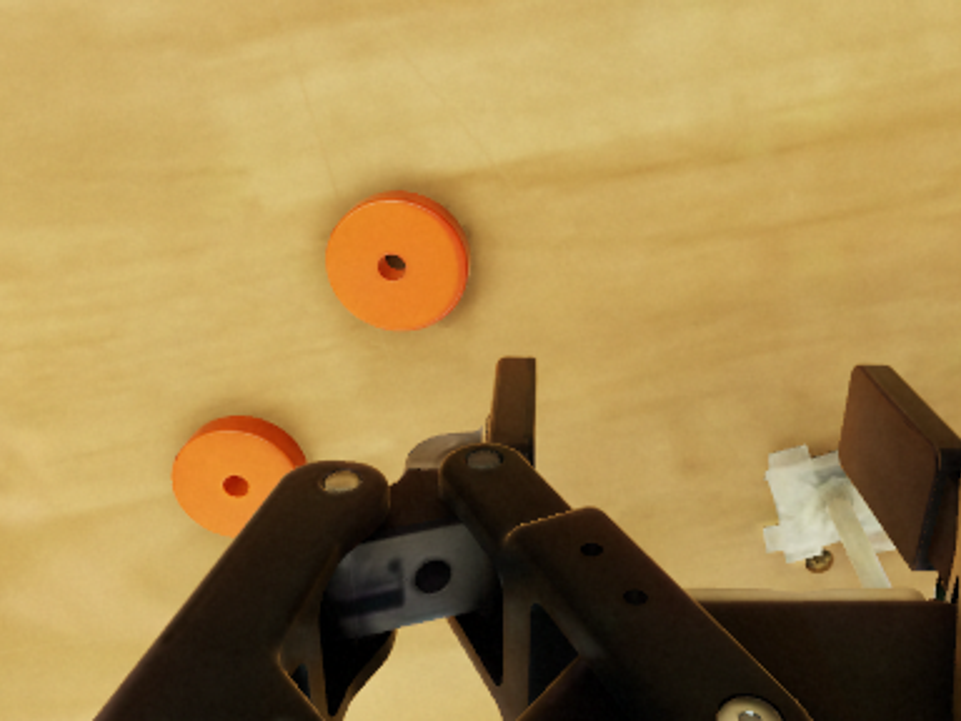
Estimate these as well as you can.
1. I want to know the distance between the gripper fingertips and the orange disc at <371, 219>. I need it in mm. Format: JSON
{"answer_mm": 101}
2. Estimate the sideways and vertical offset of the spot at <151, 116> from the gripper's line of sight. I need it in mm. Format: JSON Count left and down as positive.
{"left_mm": 126, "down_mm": -44}
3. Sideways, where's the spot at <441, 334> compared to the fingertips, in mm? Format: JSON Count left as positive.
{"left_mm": 57}
